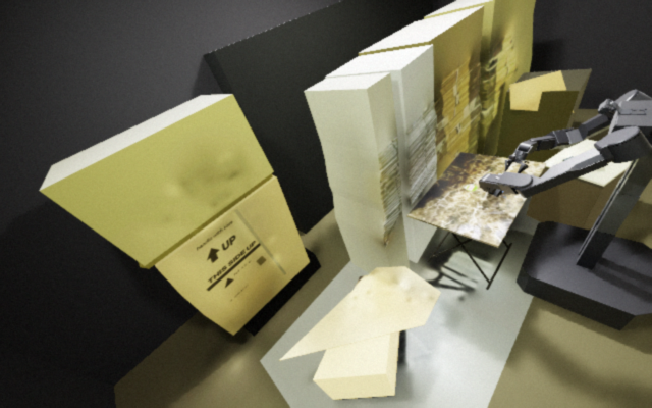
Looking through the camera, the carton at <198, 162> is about 1.5 m away.
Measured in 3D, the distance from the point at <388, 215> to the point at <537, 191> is 0.8 m.
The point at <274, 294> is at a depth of 2.2 m.
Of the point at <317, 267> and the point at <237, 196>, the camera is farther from the point at <317, 267>.
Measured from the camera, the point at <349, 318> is 1.6 m away.
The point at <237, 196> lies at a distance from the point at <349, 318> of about 1.1 m.
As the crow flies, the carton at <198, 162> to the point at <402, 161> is 1.3 m.
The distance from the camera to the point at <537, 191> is 1.2 m.
